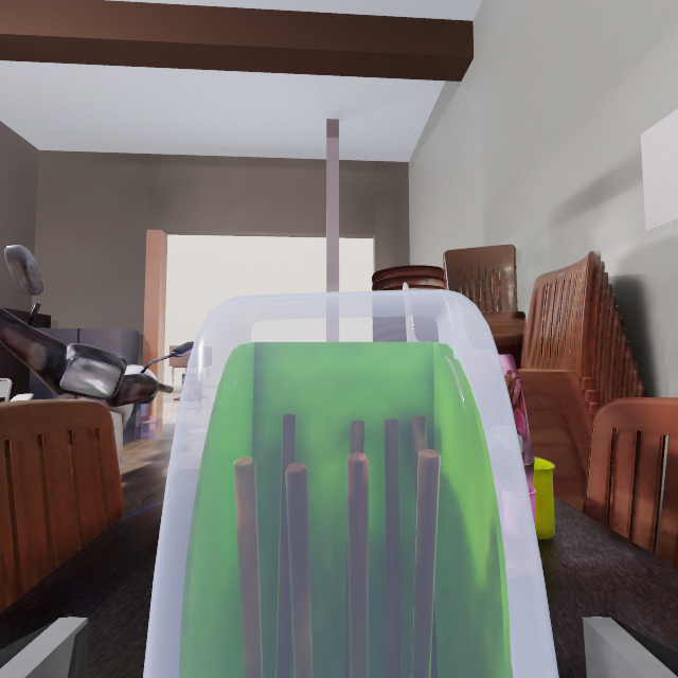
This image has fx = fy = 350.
What is the true 3D distance from pixel (653, 576) to pixel (68, 400)? Tell me briefly. The estimated distance from pixel (68, 400) to pixel (653, 576) is 91.2 centimeters.
What's farther from the viewpoint: pixel (7, 665) or pixel (653, 576)? Use a full sentence. Ranking pixel (7, 665) and pixel (653, 576) by depth, the farther comes out as pixel (653, 576).
From pixel (130, 624), how far is pixel (580, 602)? Tell me briefly. The distance from pixel (130, 624) to pixel (580, 602) is 47.5 centimeters.
How much distance lies between pixel (99, 574) and pixel (530, 333), point to point? Tell me briefly. Pixel (99, 574) and pixel (530, 333) are 169.0 centimeters apart.
For this image, determine the depth of pixel (580, 602). Tell me briefly. The picture puts pixel (580, 602) at a depth of 38.6 centimeters.
Less than 60 centimeters between the lens and pixel (130, 624)? Yes
